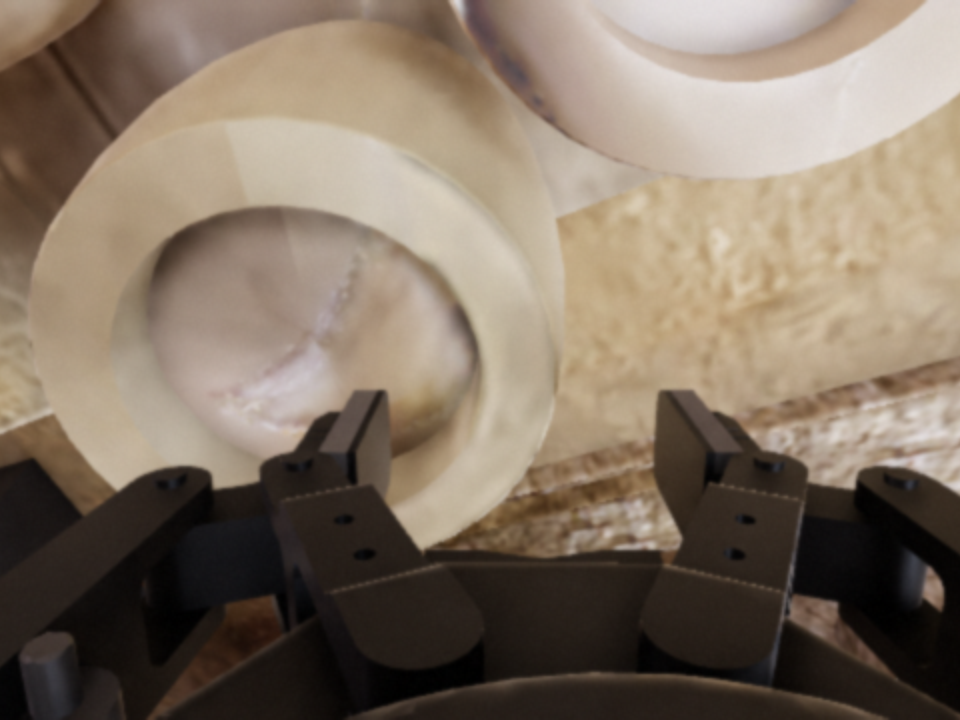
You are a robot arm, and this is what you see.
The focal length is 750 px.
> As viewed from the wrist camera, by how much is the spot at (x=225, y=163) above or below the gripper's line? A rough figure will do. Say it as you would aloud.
Up two inches.
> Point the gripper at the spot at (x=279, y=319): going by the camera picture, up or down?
Up.
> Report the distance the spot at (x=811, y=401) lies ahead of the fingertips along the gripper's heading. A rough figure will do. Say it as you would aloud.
Twelve inches.
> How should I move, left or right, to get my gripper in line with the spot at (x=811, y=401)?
Right.
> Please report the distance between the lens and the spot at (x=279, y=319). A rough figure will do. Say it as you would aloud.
Eight inches.
